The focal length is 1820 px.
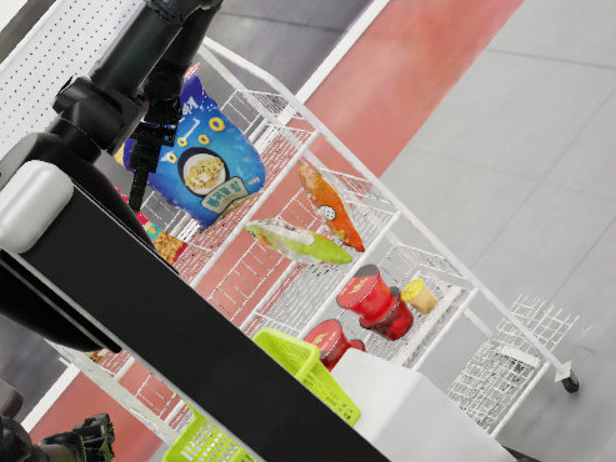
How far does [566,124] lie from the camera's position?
16.399 feet

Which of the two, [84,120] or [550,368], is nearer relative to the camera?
[84,120]

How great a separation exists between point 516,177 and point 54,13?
5.445 ft

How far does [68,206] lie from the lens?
295.8 cm

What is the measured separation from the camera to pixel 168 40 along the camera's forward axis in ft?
10.38

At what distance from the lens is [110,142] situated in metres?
3.21

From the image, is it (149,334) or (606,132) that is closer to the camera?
(149,334)

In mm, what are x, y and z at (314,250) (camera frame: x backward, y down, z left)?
(-3889, 41, -13)

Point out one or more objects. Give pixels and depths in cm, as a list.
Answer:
- white wire rack (571, 383): 415.5 cm
- orange snack bag (342, 225): 389.7 cm
- yellow-lidded cup (424, 300): 407.7 cm

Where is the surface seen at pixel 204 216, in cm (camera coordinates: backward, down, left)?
(-384.5, -3.0, 21.9)

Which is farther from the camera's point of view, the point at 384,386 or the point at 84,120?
the point at 384,386

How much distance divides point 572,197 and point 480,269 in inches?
12.13

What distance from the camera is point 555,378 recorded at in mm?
4168

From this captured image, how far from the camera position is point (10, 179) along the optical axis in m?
3.09

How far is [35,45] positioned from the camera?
12.395ft

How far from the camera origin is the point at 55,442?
10.389 ft

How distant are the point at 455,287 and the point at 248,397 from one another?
104.4cm

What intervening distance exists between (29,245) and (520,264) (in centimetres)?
203.2
